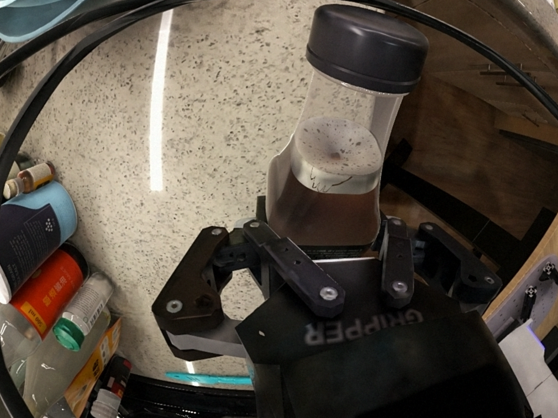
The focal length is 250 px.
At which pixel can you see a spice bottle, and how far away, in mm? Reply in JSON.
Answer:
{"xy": [112, 384], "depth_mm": 295}

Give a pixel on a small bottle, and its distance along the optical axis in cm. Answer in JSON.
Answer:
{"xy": [38, 177], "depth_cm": 18.5}

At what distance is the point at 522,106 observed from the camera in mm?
677

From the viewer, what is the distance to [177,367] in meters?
0.370

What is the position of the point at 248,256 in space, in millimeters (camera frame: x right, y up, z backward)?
(-15, -23, -119)

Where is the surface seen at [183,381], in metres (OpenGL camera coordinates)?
(-0.194, -0.350, -0.393)

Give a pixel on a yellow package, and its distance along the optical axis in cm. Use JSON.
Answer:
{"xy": [95, 368], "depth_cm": 23.3}

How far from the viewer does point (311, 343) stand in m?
0.065

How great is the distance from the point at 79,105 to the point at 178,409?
20.97 inches

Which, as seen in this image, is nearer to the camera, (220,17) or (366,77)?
(366,77)

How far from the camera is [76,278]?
23.7 centimetres

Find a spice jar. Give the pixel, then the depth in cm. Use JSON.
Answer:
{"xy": [89, 299], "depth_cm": 22.9}

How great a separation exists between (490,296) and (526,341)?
51.5cm

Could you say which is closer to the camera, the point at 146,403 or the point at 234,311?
the point at 234,311

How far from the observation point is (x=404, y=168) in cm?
116.1

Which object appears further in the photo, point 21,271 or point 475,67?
point 475,67

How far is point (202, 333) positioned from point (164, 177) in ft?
0.662

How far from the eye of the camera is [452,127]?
1.082 meters

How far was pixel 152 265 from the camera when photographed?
0.276 m

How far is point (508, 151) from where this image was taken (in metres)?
1.154

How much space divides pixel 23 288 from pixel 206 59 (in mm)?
312

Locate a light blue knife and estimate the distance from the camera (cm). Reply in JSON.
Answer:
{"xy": [228, 380], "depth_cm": 37.6}
